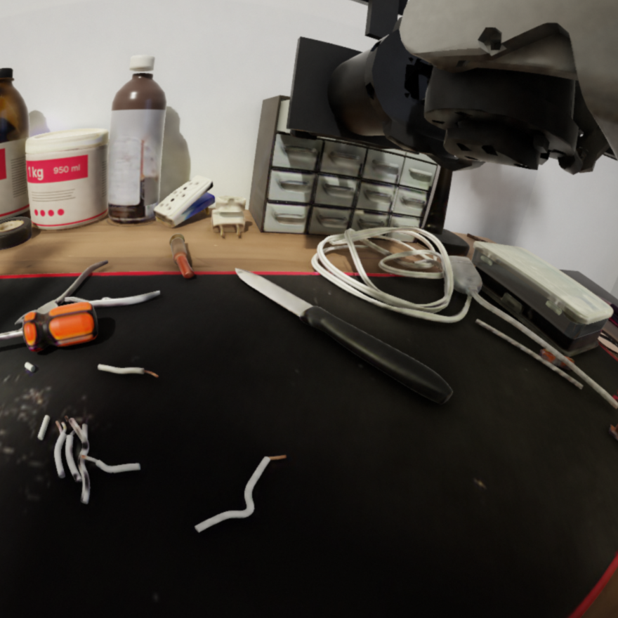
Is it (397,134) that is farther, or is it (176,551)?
(397,134)

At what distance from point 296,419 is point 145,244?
24.0cm

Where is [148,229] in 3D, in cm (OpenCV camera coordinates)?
(-17.6, -8.6, 32.1)

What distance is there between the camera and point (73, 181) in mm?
268

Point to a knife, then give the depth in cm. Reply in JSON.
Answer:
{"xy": [411, 369], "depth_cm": 17.3}

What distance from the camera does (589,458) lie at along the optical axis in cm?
13.6

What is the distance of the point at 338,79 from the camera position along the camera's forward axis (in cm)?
16.2

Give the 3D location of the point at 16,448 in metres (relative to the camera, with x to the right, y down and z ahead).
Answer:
(-0.123, 0.061, 0.090)

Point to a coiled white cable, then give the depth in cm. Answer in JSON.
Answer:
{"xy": [411, 308], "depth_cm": 25.0}

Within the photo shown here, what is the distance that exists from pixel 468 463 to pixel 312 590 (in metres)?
0.094

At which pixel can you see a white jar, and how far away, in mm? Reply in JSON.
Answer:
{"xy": [80, 188], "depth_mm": 279}

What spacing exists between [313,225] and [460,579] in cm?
35.8

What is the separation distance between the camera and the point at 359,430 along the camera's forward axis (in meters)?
0.146

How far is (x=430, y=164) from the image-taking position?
0.376 meters

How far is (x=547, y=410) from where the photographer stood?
6.79 inches

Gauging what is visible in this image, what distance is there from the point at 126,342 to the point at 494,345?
26.1cm

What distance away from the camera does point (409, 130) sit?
138 millimetres

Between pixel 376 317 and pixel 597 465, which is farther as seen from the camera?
pixel 376 317

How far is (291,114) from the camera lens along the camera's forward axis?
179mm

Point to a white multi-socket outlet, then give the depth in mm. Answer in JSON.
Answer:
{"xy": [186, 206], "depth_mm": 332}

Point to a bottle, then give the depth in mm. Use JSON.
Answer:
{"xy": [142, 165], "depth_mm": 299}

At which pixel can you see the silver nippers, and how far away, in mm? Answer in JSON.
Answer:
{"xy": [110, 303], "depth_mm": 186}

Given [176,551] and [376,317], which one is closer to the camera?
[176,551]
